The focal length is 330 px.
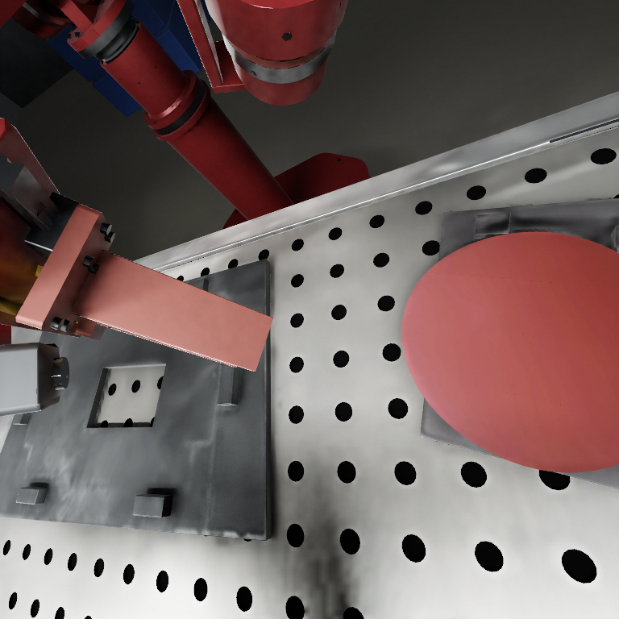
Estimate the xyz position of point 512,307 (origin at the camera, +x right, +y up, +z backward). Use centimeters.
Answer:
(10.8, 0.1, -17.5)

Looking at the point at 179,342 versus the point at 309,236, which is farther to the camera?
the point at 309,236

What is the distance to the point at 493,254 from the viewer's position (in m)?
0.189

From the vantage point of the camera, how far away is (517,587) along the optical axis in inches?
5.82

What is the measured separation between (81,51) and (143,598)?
713 millimetres

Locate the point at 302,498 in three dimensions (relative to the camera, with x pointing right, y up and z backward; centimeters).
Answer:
(-0.4, -11.8, -20.4)

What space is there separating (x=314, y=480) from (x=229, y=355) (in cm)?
12.2

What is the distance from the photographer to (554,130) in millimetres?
218

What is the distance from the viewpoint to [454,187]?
23.5cm

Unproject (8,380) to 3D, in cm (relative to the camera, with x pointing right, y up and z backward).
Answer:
(-10.1, -2.4, -10.9)

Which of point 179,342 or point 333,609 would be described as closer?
point 179,342

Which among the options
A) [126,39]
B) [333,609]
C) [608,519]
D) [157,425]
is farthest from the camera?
[126,39]

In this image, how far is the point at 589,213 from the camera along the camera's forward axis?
184 millimetres

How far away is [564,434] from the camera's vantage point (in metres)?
0.146

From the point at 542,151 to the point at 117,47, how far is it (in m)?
0.631

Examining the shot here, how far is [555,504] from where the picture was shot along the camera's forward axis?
0.152 m

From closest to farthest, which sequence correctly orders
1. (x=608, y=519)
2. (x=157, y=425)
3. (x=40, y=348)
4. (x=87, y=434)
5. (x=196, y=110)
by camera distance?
1. (x=40, y=348)
2. (x=608, y=519)
3. (x=157, y=425)
4. (x=87, y=434)
5. (x=196, y=110)

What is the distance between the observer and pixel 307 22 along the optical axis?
151 millimetres

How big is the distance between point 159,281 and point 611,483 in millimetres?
208

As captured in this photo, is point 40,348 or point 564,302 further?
point 564,302

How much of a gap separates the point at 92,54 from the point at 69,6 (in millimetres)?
57

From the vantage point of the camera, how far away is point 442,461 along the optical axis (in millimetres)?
178

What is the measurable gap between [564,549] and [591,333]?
98 mm
